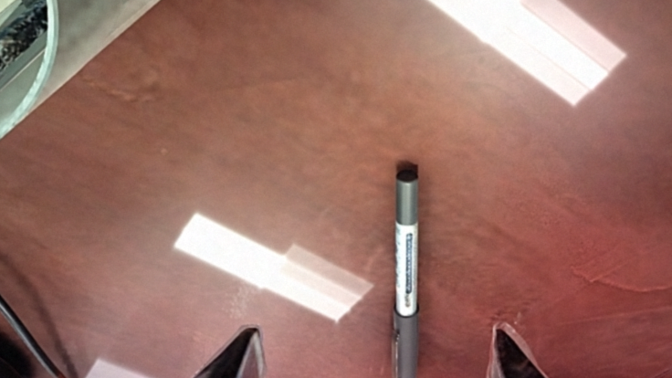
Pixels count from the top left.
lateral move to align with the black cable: Left by 17.4 cm.
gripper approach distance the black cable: 11.8 cm.
